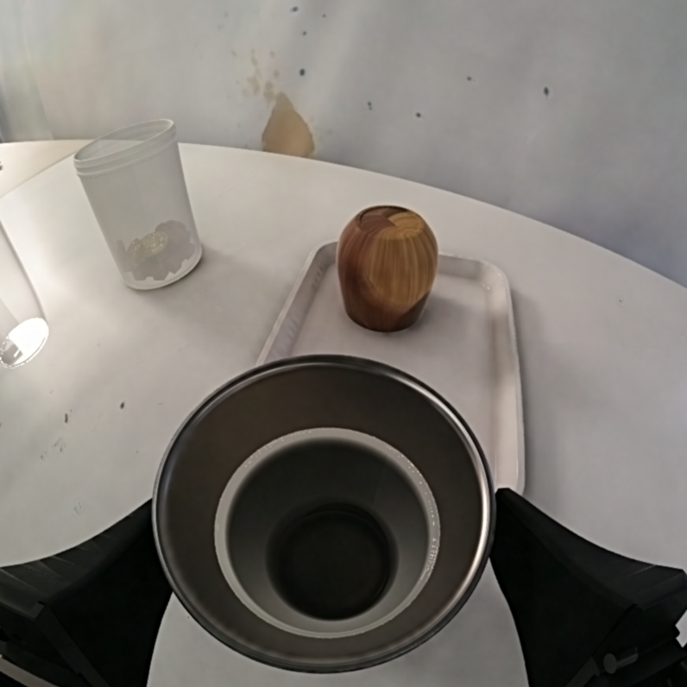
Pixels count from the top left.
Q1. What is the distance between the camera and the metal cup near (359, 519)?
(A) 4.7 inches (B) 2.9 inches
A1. (A) 4.7 inches

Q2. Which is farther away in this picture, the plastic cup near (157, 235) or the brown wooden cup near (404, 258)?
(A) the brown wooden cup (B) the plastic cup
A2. (B) the plastic cup

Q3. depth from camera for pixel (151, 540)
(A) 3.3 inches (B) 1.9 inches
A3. (A) 3.3 inches

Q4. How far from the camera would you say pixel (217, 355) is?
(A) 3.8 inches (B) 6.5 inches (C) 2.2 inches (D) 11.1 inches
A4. (D) 11.1 inches

